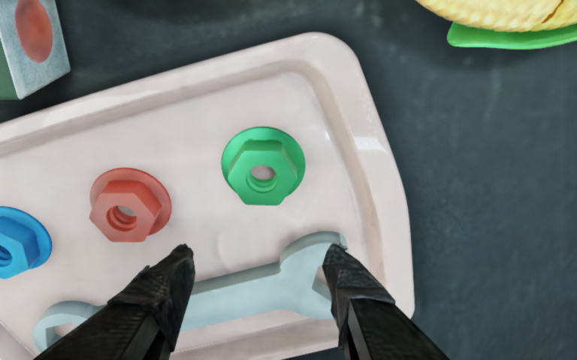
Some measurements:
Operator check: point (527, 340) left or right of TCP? right
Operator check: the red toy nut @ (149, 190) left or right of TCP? left
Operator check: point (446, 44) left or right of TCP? right
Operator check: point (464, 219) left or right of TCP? right
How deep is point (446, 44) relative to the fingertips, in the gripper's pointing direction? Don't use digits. sixty-three millimetres
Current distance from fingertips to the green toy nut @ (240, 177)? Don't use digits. thirty-eight millimetres
